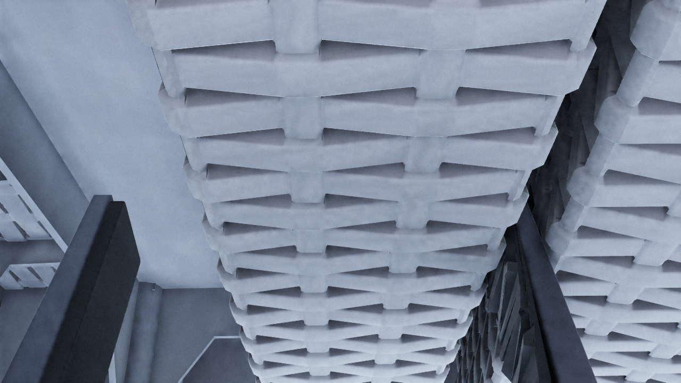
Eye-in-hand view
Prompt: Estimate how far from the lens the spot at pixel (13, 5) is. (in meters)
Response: 0.169m.

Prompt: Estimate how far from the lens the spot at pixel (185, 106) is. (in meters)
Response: 0.097m.

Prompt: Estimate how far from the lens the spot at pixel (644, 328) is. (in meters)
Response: 0.159m.

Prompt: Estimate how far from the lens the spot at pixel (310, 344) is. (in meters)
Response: 0.175m.

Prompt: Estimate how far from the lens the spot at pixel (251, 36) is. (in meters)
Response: 0.088m.

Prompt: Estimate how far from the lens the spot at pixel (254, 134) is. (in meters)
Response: 0.106m.

